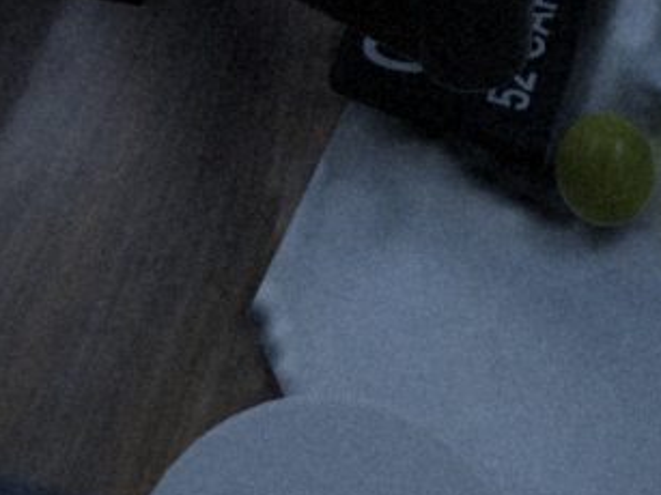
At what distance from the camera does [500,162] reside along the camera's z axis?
2.026ft

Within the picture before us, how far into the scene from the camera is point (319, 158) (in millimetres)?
632

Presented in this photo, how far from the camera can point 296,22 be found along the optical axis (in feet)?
2.186

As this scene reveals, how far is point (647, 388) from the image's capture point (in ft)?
1.851

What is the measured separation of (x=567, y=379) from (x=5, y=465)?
0.244 meters

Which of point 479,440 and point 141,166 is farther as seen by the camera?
point 141,166

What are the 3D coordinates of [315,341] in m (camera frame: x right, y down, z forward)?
(-0.007, 0.041, 0.592)

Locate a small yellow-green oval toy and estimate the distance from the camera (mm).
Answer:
(621, 177), 559 mm

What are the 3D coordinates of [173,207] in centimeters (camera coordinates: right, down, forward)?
(-7.3, -1.9, 63.1)

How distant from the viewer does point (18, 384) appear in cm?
60.3

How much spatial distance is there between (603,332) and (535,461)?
0.065 metres

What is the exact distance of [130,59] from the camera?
669mm

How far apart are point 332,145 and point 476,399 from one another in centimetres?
14.2

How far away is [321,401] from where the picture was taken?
0.362 m

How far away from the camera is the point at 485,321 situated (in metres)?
0.586

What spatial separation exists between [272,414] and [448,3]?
0.182 m

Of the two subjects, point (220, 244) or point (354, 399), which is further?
point (220, 244)

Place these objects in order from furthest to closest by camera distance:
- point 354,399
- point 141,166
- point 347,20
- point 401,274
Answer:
point 141,166
point 401,274
point 347,20
point 354,399
